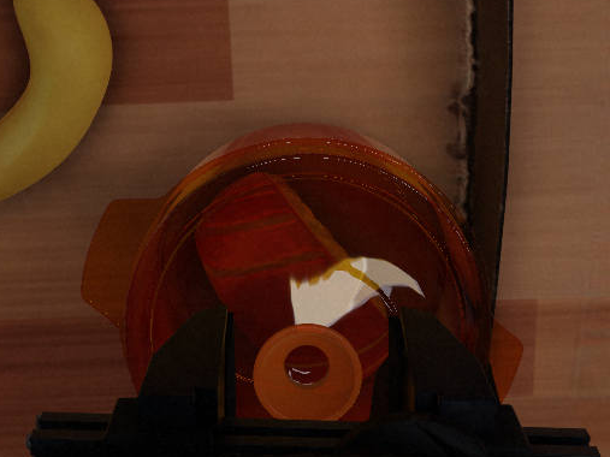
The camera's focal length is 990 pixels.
The straight-line distance between the yellow banana at (x=31, y=136) and pixel (x=468, y=170) is 4.4 inches.
The vector from pixel (x=73, y=373) to pixel (x=19, y=40) has a length of 3.6 inches.
The camera is separated from the yellow banana at (x=31, y=136) by 9.4 inches.
The distance between the lens and pixel (x=533, y=310) is 10.8 inches.
As far as I can tell, pixel (x=368, y=112) is 10.1 inches from the camera.
The camera is separated from pixel (x=502, y=313) by 10.8 inches.
Measured in 3D, the distance from pixel (x=502, y=313) to pixel (x=368, y=112) is 2.7 inches.
Pixel (x=533, y=310) and pixel (x=446, y=25) sit about 3.2 inches from each other.
